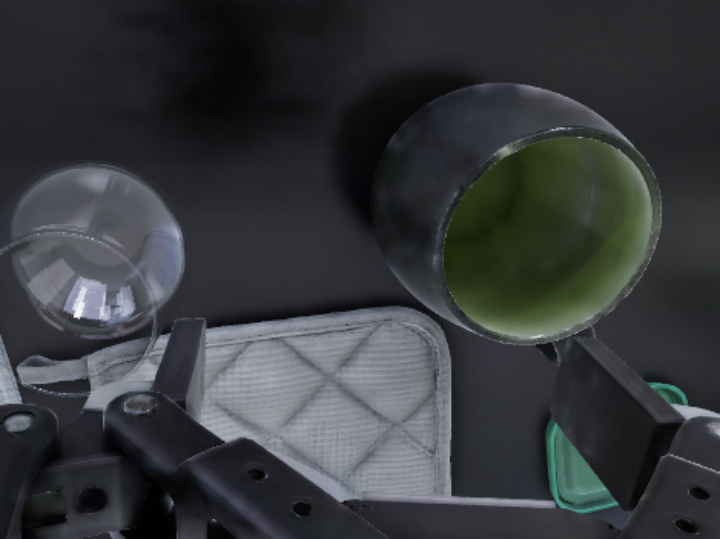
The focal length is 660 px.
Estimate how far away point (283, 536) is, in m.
0.08
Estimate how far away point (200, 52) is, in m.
0.32
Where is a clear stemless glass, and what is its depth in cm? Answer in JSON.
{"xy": [82, 257], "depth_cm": 34.6}
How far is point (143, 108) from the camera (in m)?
0.32
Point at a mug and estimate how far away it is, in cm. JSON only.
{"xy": [538, 251], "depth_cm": 33.4}
